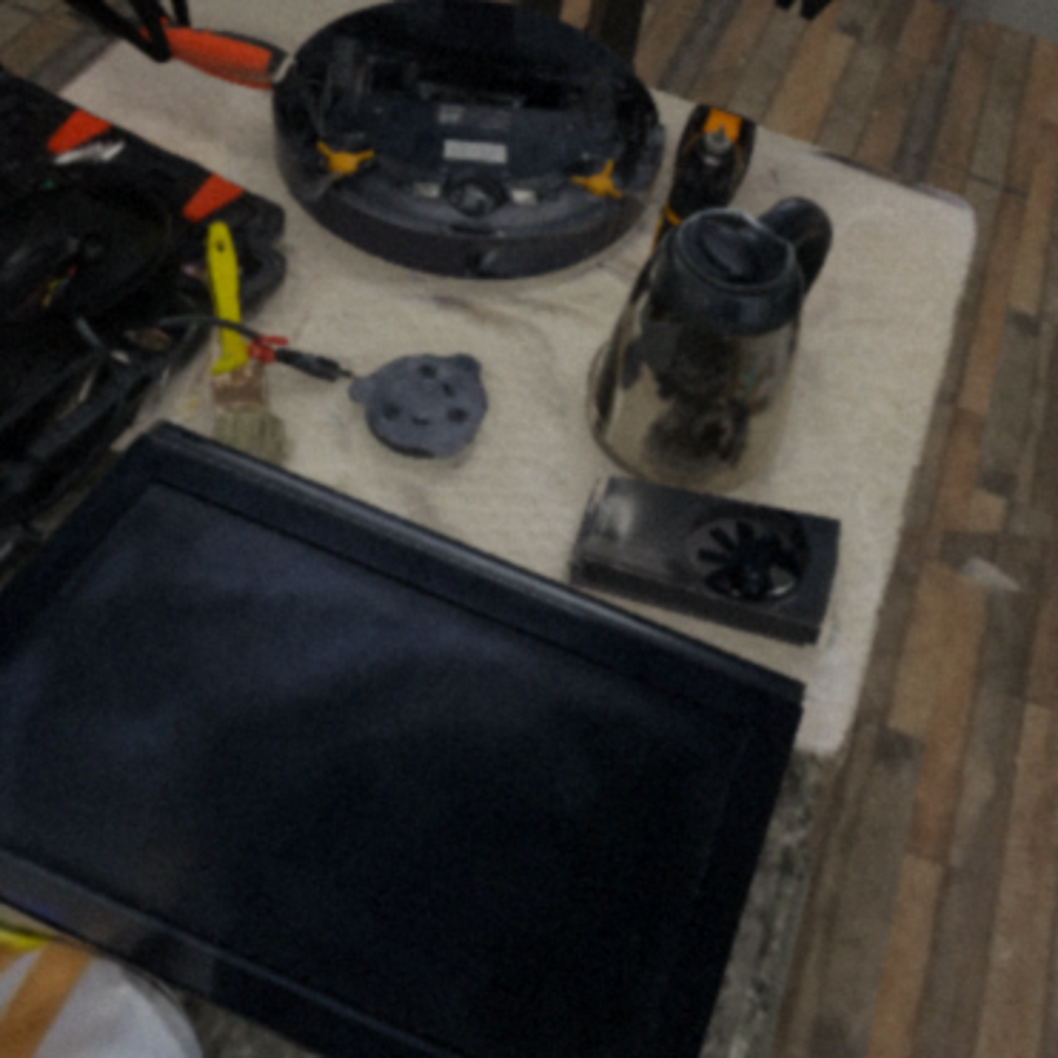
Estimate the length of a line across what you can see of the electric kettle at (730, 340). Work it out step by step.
Real size ≈ 13.0 cm
Endpoints: (619, 313), (798, 357)
Apparent size = √((798 - 619)² + (357 - 313)²) = 184 px
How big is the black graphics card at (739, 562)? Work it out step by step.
Real size ≈ 18.0 cm
Endpoints: (582, 524), (832, 586)
Apparent size = √((832 - 582)² + (586 - 524)²) = 258 px
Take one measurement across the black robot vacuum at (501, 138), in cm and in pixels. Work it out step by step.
Real size ≈ 33.3 cm
Endpoints: (274, 138), (663, 138)
Apparent size = 663 - 274 = 389 px
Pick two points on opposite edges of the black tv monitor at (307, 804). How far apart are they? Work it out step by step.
Real size ≈ 30.4 cm
Endpoints: (222, 1011), (423, 525)
Apparent size = √((423 - 222)² + (1011 - 525)²) = 526 px
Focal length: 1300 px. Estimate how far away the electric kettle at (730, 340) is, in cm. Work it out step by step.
Depth = focal length · real size / apparent size = 1300 · 13.0 / 184 = 91.8 cm
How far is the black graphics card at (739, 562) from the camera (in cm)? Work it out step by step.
Depth = focal length · real size / apparent size = 1300 · 18.0 / 258 = 90.7 cm
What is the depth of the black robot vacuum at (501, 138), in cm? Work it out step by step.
Depth = focal length · real size / apparent size = 1300 · 33.3 / 389 = 111.3 cm
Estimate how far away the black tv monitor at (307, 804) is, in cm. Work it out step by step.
Depth = focal length · real size / apparent size = 1300 · 30.4 / 526 = 75.1 cm
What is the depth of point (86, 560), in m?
0.785
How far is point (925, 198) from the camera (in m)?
1.267
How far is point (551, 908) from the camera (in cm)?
70.4
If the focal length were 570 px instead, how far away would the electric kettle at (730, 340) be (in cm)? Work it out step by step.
Depth = focal length · real size / apparent size = 570 · 13.0 / 184 = 40.3 cm
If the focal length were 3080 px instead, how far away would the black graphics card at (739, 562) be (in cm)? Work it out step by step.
Depth = focal length · real size / apparent size = 3080 · 18.0 / 258 = 214.9 cm
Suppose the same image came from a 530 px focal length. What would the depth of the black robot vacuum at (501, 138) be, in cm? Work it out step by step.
Depth = focal length · real size / apparent size = 530 · 33.3 / 389 = 45.4 cm
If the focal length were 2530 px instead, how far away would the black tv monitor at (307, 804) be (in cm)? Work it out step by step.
Depth = focal length · real size / apparent size = 2530 · 30.4 / 526 = 146.2 cm
